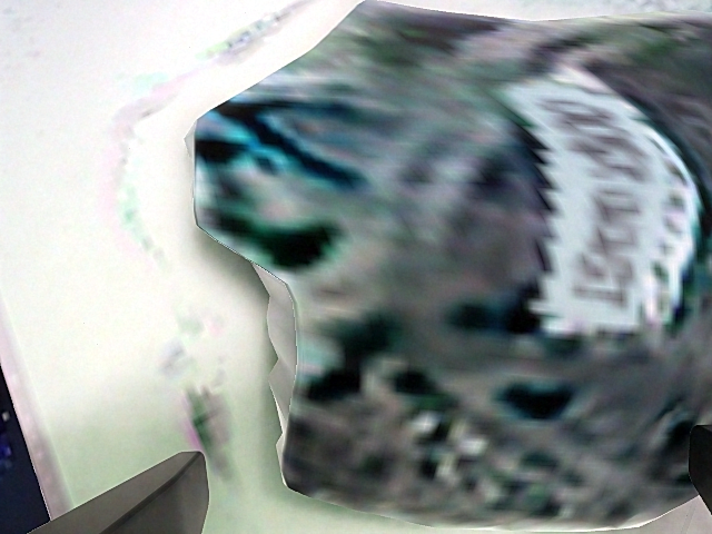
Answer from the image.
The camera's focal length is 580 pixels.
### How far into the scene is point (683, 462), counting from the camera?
I'd say 4.3 in.

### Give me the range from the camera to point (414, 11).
The camera is 6.3 in from point (414, 11).

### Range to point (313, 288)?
Point (313, 288) sits about 4.7 in away.

